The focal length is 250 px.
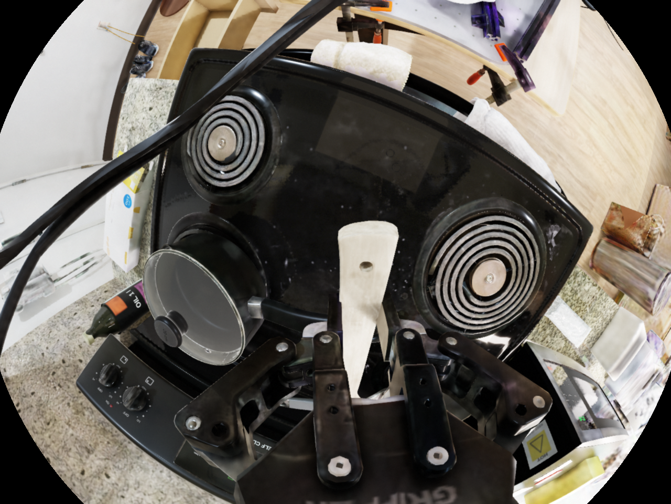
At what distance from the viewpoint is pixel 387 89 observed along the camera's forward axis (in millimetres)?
259

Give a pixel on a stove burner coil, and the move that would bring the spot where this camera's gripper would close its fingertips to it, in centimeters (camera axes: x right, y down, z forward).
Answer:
(487, 285), offset (21.4, 1.7, 17.1)

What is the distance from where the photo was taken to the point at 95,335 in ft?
1.095

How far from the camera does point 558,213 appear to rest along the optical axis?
0.882 ft

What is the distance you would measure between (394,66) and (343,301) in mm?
356

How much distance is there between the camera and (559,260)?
0.291 metres

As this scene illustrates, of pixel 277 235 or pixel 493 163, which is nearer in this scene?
pixel 493 163

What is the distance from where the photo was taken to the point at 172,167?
1.157 feet

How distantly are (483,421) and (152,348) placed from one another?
1.914ft

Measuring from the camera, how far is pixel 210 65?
0.280m

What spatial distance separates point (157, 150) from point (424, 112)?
297 mm

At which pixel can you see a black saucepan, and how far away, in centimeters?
(241,285), 31.5 centimeters

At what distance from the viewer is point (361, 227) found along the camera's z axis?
0.104m

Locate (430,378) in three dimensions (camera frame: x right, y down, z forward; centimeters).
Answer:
(3.2, 4.3, 7.1)

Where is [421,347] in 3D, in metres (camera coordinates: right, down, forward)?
(0.035, 0.039, 0.091)

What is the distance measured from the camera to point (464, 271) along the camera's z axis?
317 millimetres

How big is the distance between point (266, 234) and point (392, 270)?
7.73 inches

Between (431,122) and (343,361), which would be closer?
(343,361)

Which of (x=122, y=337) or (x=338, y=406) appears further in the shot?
(x=122, y=337)
